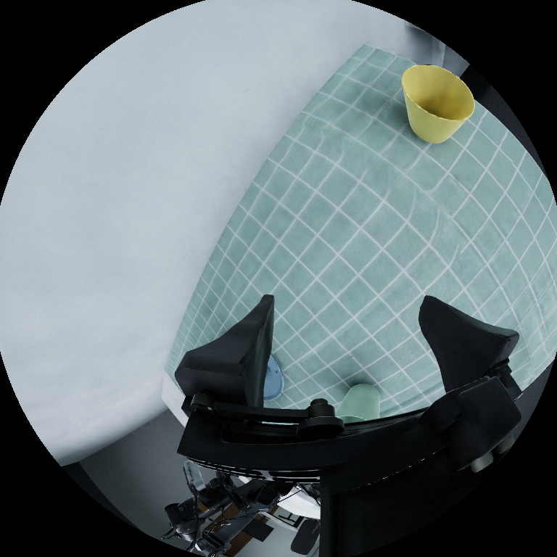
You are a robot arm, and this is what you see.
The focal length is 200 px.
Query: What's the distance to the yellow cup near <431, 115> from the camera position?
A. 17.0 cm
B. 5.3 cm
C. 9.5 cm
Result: C. 9.5 cm
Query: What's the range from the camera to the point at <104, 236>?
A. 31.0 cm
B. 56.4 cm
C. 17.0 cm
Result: C. 17.0 cm
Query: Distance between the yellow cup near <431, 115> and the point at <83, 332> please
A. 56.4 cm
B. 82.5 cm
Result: A. 56.4 cm
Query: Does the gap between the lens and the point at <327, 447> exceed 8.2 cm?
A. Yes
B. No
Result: B. No
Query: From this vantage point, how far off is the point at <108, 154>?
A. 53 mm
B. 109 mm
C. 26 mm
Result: B. 109 mm
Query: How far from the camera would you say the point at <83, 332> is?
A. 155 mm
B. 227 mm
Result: B. 227 mm
